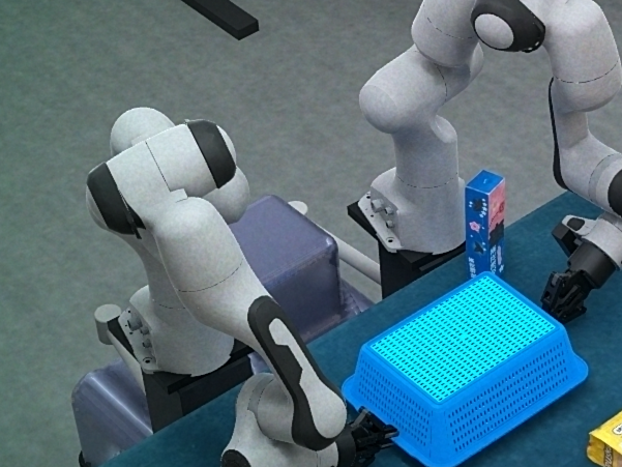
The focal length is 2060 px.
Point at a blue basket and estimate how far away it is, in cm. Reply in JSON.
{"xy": [481, 293], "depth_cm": 342.0}
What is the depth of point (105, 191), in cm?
290.3
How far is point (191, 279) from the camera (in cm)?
290.7
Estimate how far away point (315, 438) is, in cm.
301.0
